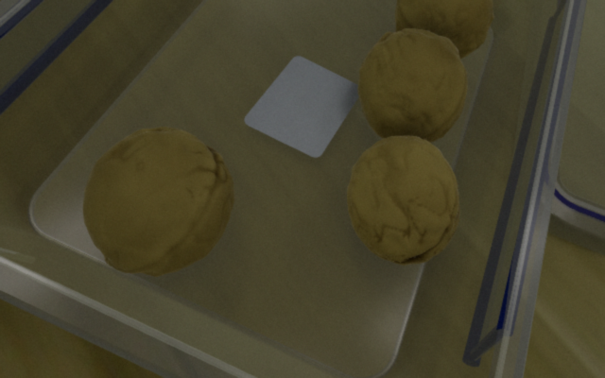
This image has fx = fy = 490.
**The walnut at (394, 186) — depth? (in inches) Format: JSON**
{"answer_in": 5.4}

**Would you say the walnut at (394, 186) is wider than 2 inches? Format: JSON**
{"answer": false}

